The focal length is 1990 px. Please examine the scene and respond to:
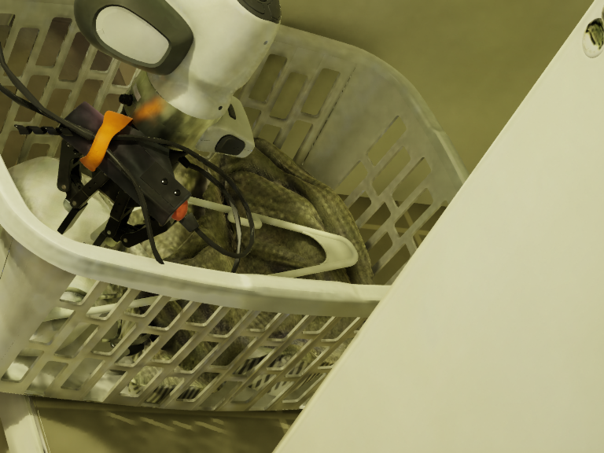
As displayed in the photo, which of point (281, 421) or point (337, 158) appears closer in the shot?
point (281, 421)

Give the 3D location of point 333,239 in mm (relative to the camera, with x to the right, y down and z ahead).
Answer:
(35, 14, 2178)

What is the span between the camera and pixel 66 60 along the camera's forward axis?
241.1 centimetres

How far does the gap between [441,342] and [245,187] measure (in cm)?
74.0

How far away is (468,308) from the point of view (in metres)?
1.479

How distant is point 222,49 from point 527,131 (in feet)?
1.423

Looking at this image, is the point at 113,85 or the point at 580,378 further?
the point at 113,85

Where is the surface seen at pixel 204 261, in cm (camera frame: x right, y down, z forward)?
(-10.2, 3.7, 209.2)

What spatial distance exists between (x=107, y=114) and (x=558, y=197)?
57.3cm

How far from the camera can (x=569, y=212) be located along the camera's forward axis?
4.565 feet

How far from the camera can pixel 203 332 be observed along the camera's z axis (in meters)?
1.931

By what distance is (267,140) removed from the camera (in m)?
2.268

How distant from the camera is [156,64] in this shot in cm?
180.0

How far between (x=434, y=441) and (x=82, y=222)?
27.13 inches

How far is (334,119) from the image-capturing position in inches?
89.75

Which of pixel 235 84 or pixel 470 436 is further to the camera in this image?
pixel 235 84

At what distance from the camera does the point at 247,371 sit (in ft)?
6.972
